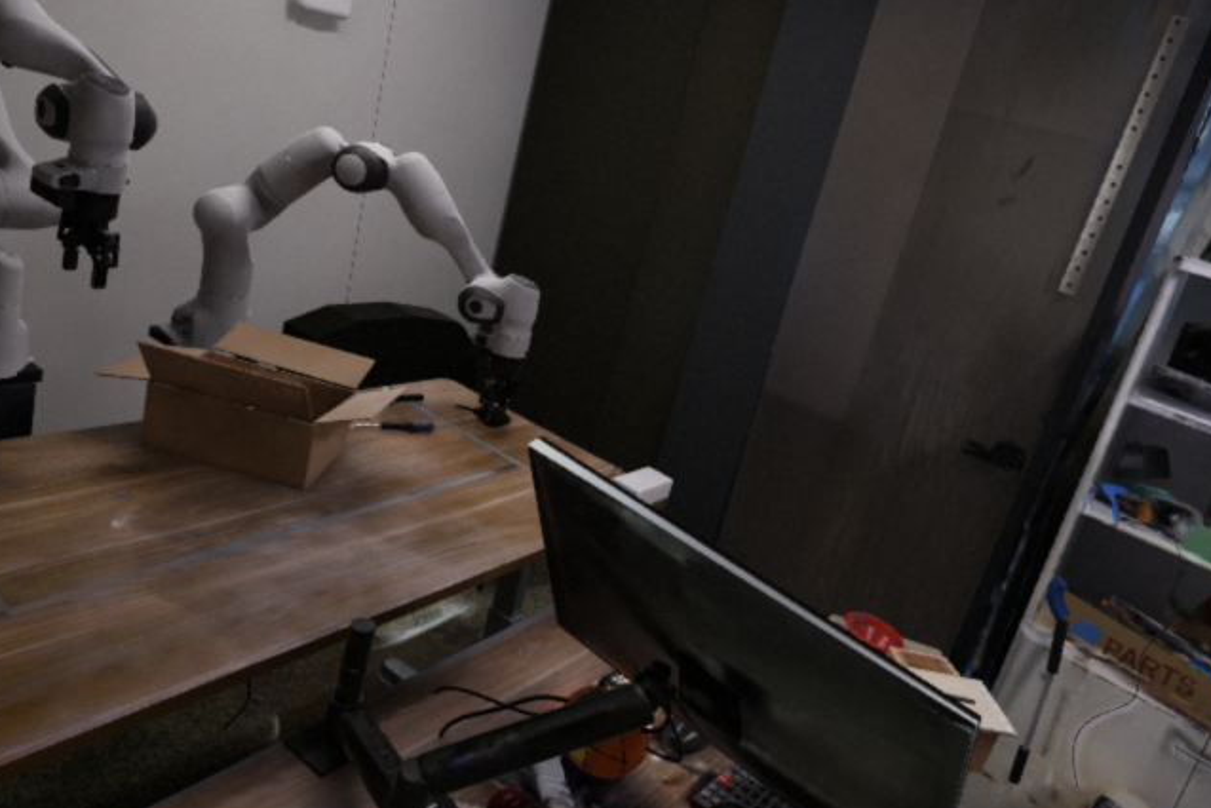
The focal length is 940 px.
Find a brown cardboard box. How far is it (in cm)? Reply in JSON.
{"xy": [263, 434], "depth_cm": 167.8}
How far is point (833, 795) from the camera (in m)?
1.103
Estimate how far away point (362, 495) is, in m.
1.745
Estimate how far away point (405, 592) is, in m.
1.478
